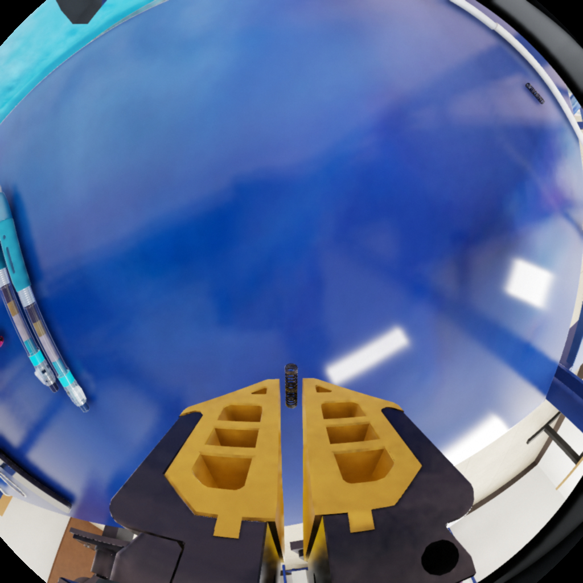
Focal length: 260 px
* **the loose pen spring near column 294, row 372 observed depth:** 8.3 cm
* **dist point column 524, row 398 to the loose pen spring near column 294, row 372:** 26.4 cm
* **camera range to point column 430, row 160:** 9.9 cm
